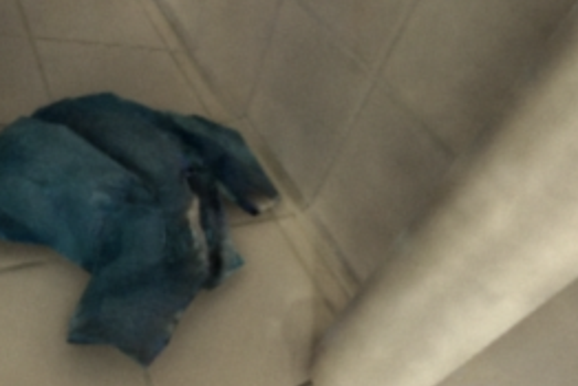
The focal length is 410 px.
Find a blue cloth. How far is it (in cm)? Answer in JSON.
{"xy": [45, 166], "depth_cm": 19.8}
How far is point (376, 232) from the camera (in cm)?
25.9
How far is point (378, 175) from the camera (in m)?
0.250
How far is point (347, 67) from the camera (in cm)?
25.7
